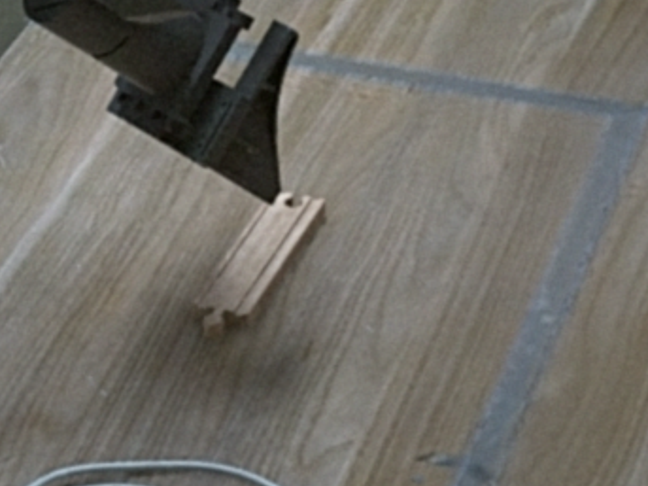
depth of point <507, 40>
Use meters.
About 2.39 meters
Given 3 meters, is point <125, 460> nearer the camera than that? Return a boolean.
True
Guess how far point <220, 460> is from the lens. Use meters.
About 1.95 meters
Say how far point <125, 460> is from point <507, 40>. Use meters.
About 0.59 meters
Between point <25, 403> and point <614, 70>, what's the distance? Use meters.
About 0.58 meters
